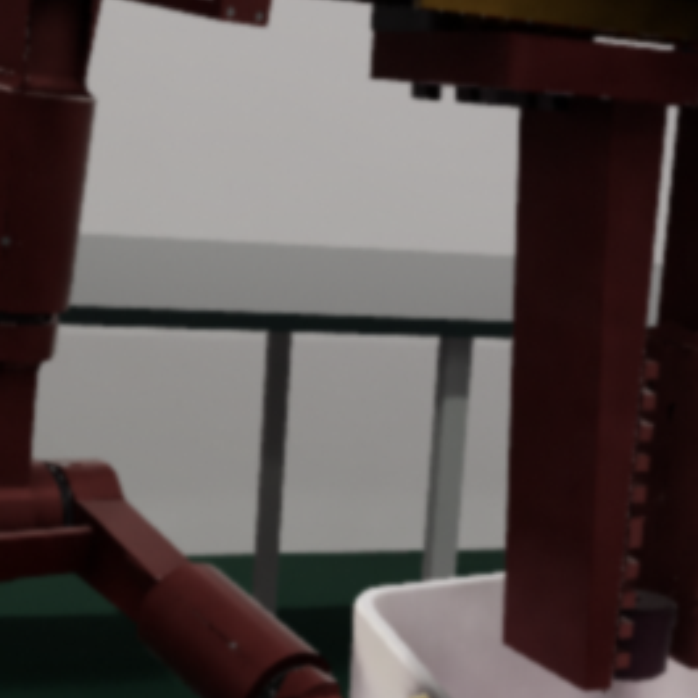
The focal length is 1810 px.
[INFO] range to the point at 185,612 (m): 0.998
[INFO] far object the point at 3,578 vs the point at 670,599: point at 3,578
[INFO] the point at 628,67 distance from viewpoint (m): 0.207
